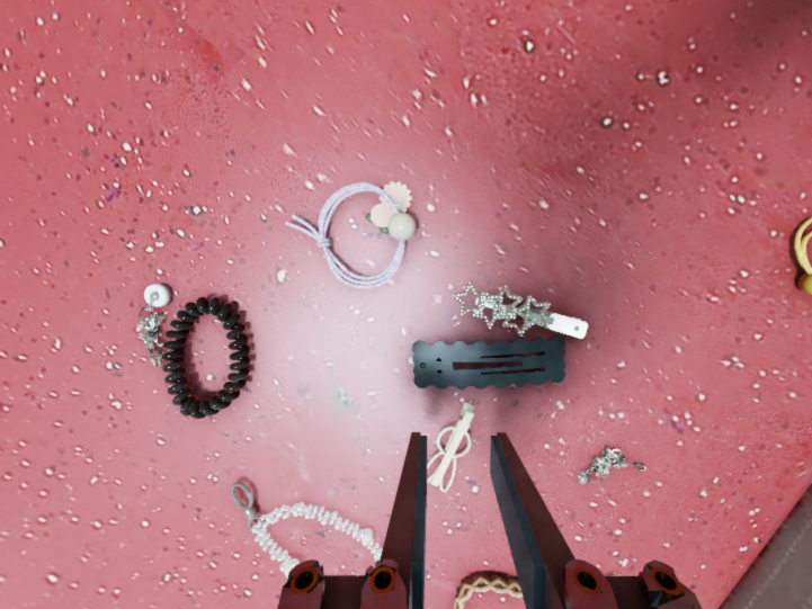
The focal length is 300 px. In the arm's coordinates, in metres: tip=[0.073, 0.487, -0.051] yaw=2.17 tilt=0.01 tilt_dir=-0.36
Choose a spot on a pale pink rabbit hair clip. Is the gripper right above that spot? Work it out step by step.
Pale pink rabbit hair clip: at (454, 438)
Where the gripper would land: (454, 415)
Offset right in the image: about 0.000 m
Offset up in the image: about -0.009 m
Image right, in the arm's axes = (cos(yaw), sin(yaw)) = (cos(2.17), sin(2.17)) = (-0.564, 0.826)
Image up, in the arm's axes = (-sin(yaw), cos(yaw)) = (-0.826, -0.564)
Move = offset right * image right + offset up * image up = 0.000 * (-0.564, 0.826) + (-0.009) * (-0.826, -0.564) = (0.007, 0.005) m
Target = tip + move = (0.073, 0.487) + (0.007, 0.005) = (0.080, 0.492) m
Length of the move = sqrt(0.007^2 + 0.005^2) = 0.009 m
Lined up (within 0.02 m)? 0.009 < 0.02, so yes
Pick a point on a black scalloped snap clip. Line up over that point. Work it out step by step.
Black scalloped snap clip: at (554, 374)
Where the gripper would land: (454, 415)
Offset right in the image: about 0.056 m
Offset up in the image: about 0.026 m
Image right, in the arm's axes = (cos(yaw), sin(yaw)) = (cos(2.17), sin(2.17)) = (-0.564, 0.826)
Image up, in the arm's axes = (-sin(yaw), cos(yaw)) = (-0.826, -0.564)
Move = offset right * image right + offset up * image up = 0.056 * (-0.564, 0.826) + 0.026 * (-0.826, -0.564) = (-0.053, 0.032) m
Target = tip + move = (0.073, 0.487) + (-0.053, 0.032) = (0.020, 0.519) m
Length of the move = sqrt((-0.053)^2 + 0.032^2) = 0.062 m
Lined up before moving (within 0.02 m)? 0.062 >= 0.02, so no
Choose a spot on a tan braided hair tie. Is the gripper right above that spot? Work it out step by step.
Tan braided hair tie: at (490, 581)
Where the gripper would land: (454, 415)
Offset right in the image: about 0.023 m
Offset up in the image: about -0.101 m
Image right, in the arm's axes = (cos(yaw), sin(yaw)) = (cos(2.17), sin(2.17)) = (-0.564, 0.826)
Image up, in the arm's axes = (-sin(yaw), cos(yaw)) = (-0.826, -0.564)
Move = offset right * image right + offset up * image up = 0.023 * (-0.564, 0.826) + (-0.101) * (-0.826, -0.564) = (0.070, 0.076) m
Target = tip + move = (0.073, 0.487) + (0.070, 0.076) = (0.143, 0.563) m
Length of the move = sqrt(0.070^2 + 0.076^2) = 0.103 m
Lined up (within 0.02 m)? 0.103 >= 0.02, so no
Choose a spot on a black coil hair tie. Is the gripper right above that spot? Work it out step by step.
Black coil hair tie: at (210, 306)
Where the gripper would land: (454, 415)
Offset right in the image: about -0.130 m
Offset up in the image: about 0.065 m
Image right, in the arm's axes = (cos(yaw), sin(yaw)) = (cos(2.17), sin(2.17)) = (-0.564, 0.826)
Image up, in the arm's axes = (-sin(yaw), cos(yaw)) = (-0.826, -0.564)
Move = offset right * image right + offset up * image up = -0.130 * (-0.564, 0.826) + 0.065 * (-0.826, -0.564) = (0.020, -0.144) m
Target = tip + move = (0.073, 0.487) + (0.020, -0.144) = (0.093, 0.343) m
Length of the move = sqrt(0.020^2 + (-0.144)^2) = 0.145 m
Lined up (within 0.02 m)? 0.145 >= 0.02, so no
